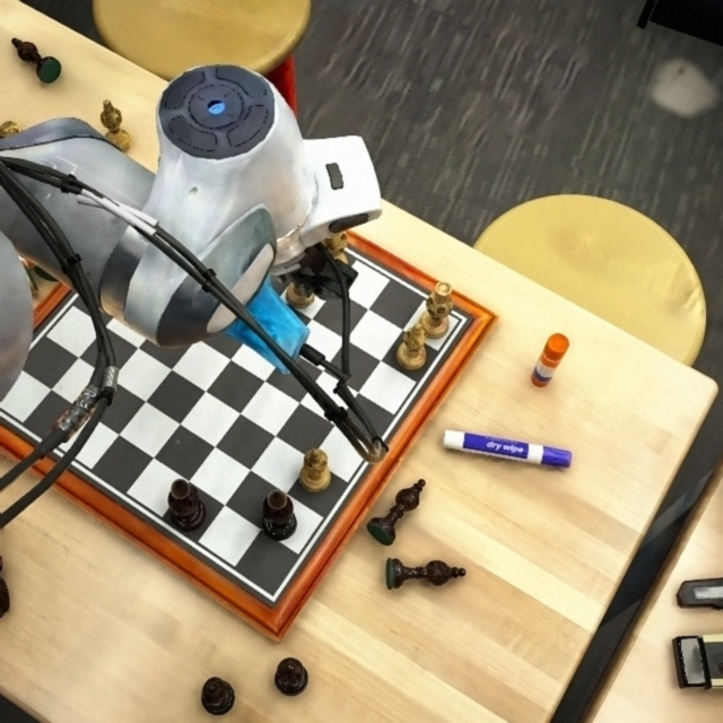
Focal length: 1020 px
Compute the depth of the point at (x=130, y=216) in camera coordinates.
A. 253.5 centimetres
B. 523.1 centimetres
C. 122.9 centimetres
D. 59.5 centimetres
D
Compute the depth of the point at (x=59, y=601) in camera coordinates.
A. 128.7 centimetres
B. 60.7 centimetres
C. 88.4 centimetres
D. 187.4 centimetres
C
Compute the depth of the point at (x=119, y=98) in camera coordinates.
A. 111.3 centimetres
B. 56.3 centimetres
A
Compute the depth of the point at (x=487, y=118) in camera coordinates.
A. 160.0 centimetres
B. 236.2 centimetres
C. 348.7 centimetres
B
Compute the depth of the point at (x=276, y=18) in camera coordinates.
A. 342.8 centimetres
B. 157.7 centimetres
B
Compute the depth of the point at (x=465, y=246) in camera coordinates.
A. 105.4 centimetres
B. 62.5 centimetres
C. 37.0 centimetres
A
